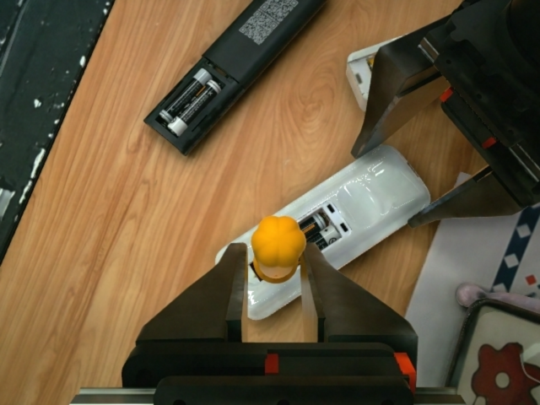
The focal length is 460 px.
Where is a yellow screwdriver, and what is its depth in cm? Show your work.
Pixel: (284, 238)
Opposite edges: (253, 249), (303, 249)
Size in pixels = 303 - 253 = 50 px
Actual size ≈ 1.5 cm
Distance = focal length · actual size / size in pixels = 460 · 1.5 / 50 = 13.8 cm
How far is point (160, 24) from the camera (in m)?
0.34
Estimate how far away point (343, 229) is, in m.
0.28
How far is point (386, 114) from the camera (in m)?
0.24
